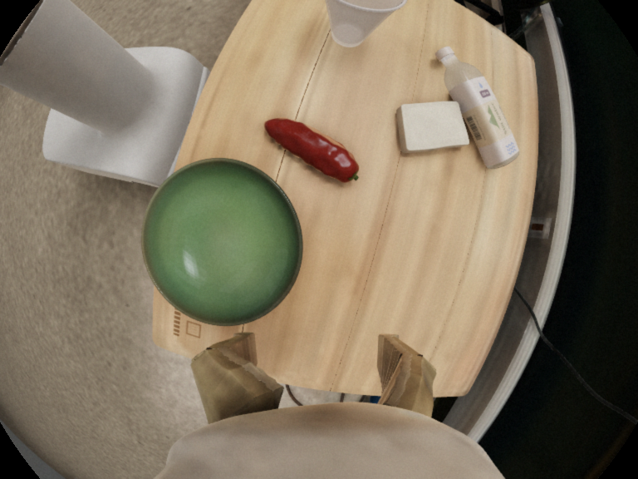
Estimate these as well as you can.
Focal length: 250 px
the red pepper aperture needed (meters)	0.043
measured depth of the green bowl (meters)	0.318
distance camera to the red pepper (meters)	0.292
